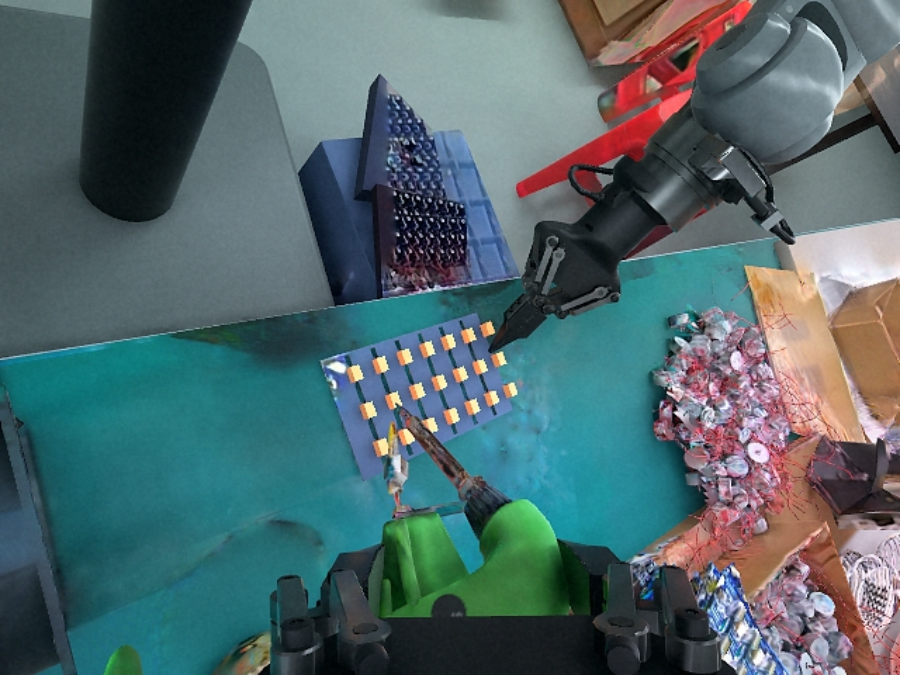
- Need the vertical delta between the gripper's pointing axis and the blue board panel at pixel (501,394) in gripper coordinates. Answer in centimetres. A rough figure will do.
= 5 up
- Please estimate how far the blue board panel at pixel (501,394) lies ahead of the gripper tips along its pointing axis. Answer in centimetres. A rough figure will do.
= 29
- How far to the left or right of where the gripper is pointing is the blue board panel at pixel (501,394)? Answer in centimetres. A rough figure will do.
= 4 to the right
